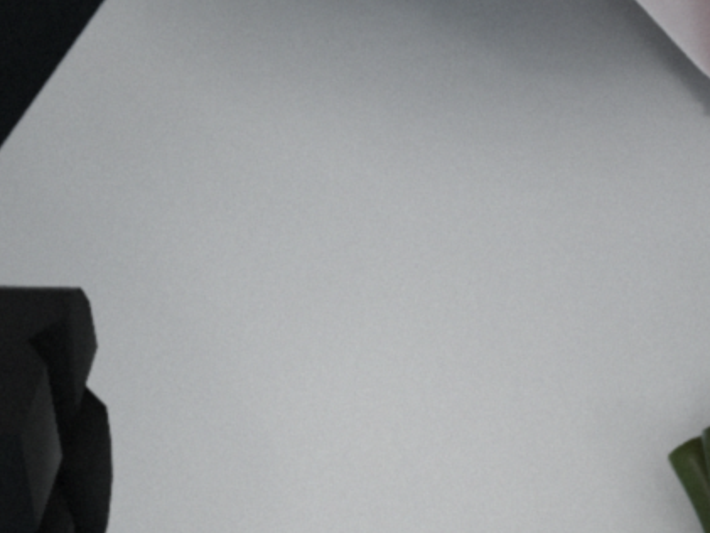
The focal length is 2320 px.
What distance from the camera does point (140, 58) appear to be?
0.331 m

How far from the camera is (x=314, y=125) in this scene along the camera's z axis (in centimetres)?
32.2

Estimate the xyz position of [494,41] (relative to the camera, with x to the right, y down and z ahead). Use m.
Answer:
(0.019, -0.031, 0.320)

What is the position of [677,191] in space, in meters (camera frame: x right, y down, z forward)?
(0.043, -0.010, 0.309)

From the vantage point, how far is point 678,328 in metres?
0.303

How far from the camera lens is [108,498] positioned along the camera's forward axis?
147 mm

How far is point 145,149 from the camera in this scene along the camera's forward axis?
327 mm

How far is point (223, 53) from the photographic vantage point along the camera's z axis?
32.8 centimetres

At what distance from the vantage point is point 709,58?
276 millimetres

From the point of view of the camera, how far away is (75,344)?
138mm

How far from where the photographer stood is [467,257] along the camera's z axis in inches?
12.30
